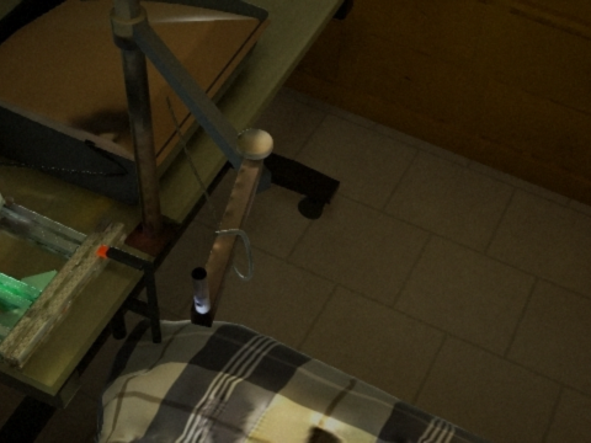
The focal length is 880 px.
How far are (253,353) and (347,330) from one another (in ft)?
2.99

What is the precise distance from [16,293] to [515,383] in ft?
4.45

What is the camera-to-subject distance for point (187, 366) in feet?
4.46

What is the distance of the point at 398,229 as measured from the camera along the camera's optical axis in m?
2.50

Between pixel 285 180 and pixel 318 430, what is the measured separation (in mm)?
1184

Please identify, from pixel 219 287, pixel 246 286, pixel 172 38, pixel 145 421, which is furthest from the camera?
pixel 246 286

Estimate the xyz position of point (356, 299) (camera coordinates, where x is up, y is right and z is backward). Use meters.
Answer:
(-0.209, 0.163, -2.340)

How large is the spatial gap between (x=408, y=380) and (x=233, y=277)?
1.778 ft

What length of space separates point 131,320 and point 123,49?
1.27 m

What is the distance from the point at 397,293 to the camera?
2360 millimetres

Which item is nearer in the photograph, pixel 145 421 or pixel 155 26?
pixel 145 421

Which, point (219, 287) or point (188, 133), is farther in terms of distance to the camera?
point (188, 133)

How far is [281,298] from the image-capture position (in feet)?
7.64

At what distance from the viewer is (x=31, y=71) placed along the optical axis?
4.510ft

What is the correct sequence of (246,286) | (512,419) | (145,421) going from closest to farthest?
(145,421) → (512,419) → (246,286)

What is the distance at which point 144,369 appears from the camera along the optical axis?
141.1 centimetres

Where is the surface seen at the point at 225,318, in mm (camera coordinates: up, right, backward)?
(-251, -180, -2279)

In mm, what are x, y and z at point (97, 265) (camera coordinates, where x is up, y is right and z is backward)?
(-66, -300, -1339)

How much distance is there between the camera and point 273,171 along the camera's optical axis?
2.40 meters

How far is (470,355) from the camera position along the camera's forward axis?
224.8cm

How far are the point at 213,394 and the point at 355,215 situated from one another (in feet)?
4.21

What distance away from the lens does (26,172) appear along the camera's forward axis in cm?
148.6

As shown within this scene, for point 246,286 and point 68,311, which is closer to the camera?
point 68,311
